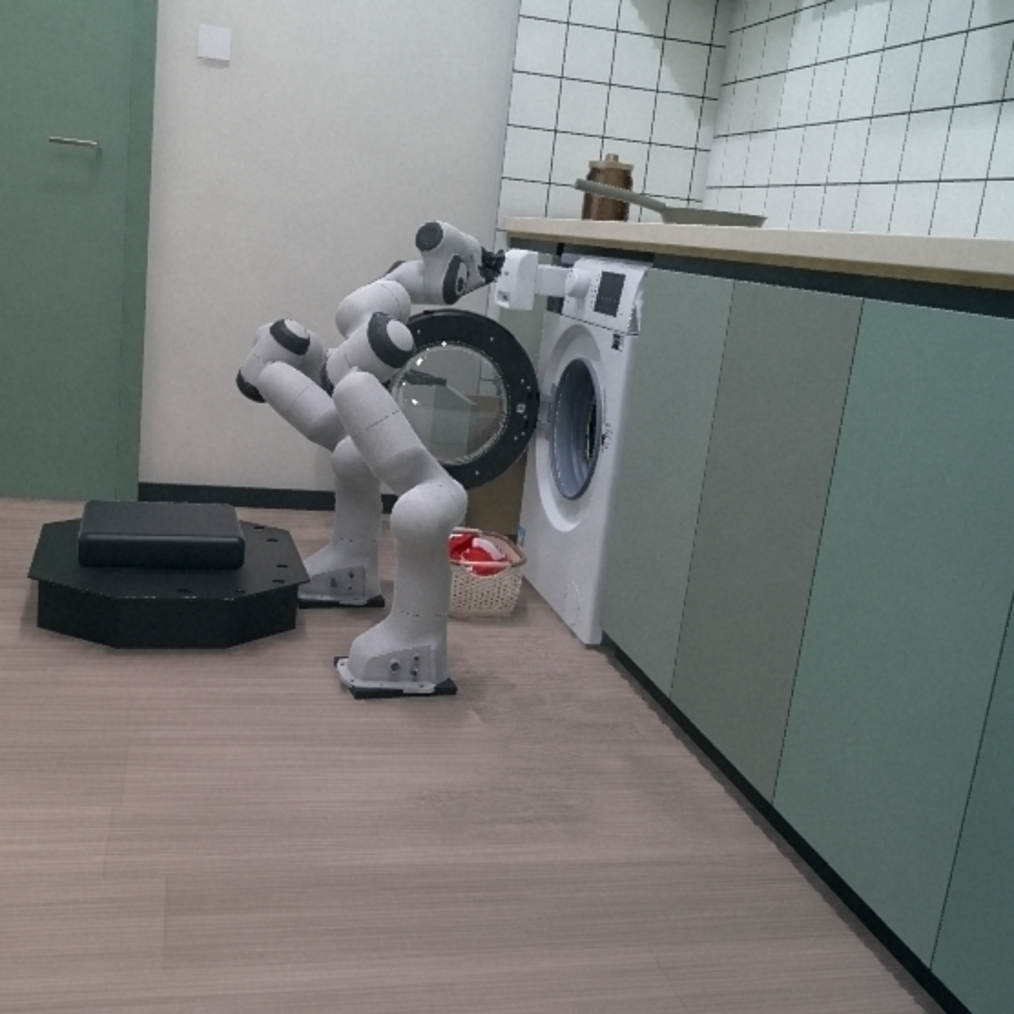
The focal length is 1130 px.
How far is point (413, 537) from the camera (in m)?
2.05
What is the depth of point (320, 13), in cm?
312.5
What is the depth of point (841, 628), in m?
1.57
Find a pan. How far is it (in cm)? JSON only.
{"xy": [611, 192], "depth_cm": 258.7}
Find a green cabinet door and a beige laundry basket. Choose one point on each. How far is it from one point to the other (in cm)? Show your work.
Green cabinet door: pixel (785, 456), depth ≈ 173.8 cm
Beige laundry basket: pixel (465, 600), depth ≈ 260.6 cm
Gap in the image plane ≈ 57.1 cm
Depth gap = 260.6 − 173.8 = 86.8 cm
Distance = √(gap in the image plane² + depth gap²) = √(57.1² + 86.8²) = 103.9 cm
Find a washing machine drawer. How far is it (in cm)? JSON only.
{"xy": [520, 267], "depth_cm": 270.9}
